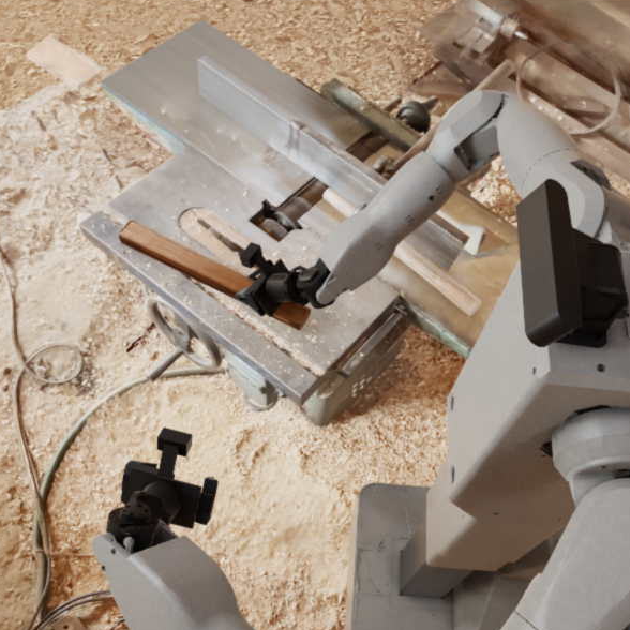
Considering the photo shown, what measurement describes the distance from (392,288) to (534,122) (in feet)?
1.826

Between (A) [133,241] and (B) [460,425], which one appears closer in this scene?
(B) [460,425]

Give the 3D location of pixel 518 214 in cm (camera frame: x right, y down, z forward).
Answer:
(21.1, -10.4, 72.1)

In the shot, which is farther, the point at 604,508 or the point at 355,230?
the point at 355,230

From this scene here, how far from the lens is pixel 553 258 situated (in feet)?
2.118

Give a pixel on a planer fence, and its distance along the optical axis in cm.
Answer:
[239,103], 174.1 cm

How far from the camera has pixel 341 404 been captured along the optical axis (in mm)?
2325

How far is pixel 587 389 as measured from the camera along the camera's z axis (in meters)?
0.699

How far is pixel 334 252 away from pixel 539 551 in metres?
0.837

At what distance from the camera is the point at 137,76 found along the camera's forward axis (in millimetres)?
1876

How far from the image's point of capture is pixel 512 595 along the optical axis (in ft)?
5.407

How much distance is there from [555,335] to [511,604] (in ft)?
4.135

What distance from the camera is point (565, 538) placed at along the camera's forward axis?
2.350 feet

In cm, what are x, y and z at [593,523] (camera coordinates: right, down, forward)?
(29.1, 21.8, 70.3)

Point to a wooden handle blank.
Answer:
(132, 230)

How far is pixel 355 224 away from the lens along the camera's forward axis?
1.315m

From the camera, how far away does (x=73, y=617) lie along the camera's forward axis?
6.414 ft

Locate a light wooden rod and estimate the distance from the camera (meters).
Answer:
(432, 276), 1.561 meters

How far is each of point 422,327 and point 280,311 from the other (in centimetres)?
34.5

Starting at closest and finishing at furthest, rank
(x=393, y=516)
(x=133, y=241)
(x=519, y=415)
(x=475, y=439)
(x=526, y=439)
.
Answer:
1. (x=519, y=415)
2. (x=526, y=439)
3. (x=475, y=439)
4. (x=133, y=241)
5. (x=393, y=516)
